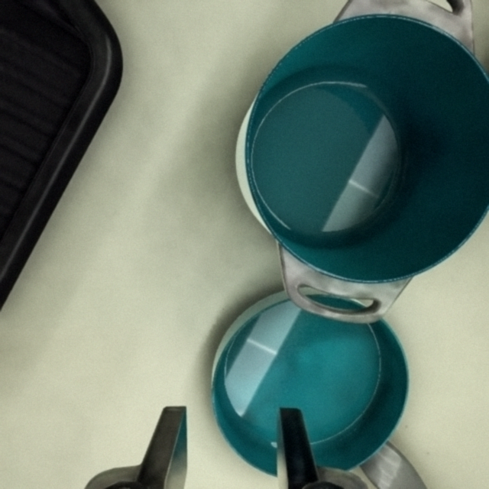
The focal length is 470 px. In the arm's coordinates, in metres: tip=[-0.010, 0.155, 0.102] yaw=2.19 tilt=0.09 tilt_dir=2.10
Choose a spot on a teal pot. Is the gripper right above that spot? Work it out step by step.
Teal pot: pixel (369, 107)
Going straight down, the gripper lands at: (216, 303)
Error right in the image ≈ 0.092 m
Error up in the image ≈ 0.116 m
Image right, in the arm's axes = (cos(yaw), sin(yaw)) = (cos(2.19), sin(2.19)) = (-0.580, 0.814)
Image up, in the arm's axes = (-sin(yaw), cos(yaw)) = (-0.814, -0.580)
Move = error right × image right + error up × image up = 0.092 × (-0.580, 0.814) + 0.116 × (-0.814, -0.580) = (-0.148, 0.008) m
Goal = tip + move = (-0.010, 0.155) + (-0.148, 0.008) = (-0.158, 0.163) m
Length of the move = √((-0.148)² + 0.008²) = 0.148 m
Lined up (within 0.02 m)? 0.148 ≥ 0.02, so no
